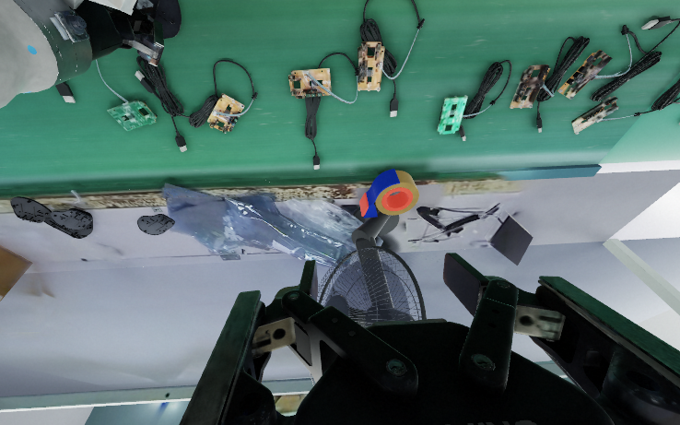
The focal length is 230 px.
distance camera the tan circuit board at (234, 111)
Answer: 17.9 in.
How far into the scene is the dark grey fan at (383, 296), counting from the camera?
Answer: 18.1 in.
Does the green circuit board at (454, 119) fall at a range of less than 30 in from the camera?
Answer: Yes.
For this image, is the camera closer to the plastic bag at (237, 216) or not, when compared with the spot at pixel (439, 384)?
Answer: No.
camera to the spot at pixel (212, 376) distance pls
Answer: 2.6 in.
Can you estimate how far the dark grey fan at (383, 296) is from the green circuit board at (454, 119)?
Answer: 15.5 in.
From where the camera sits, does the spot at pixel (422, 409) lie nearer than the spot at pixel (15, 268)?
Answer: Yes.
